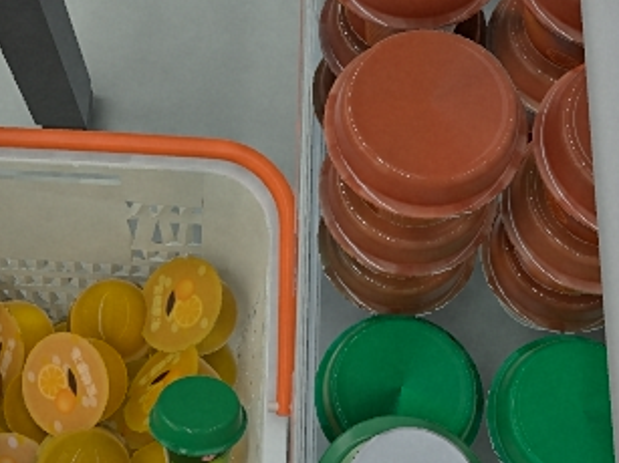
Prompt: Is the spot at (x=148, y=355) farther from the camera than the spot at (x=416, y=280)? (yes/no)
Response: Yes.

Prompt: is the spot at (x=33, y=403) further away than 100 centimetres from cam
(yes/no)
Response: No.

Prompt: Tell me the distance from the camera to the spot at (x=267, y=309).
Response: 65 centimetres.

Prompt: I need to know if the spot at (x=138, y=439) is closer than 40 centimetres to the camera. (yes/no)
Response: No.

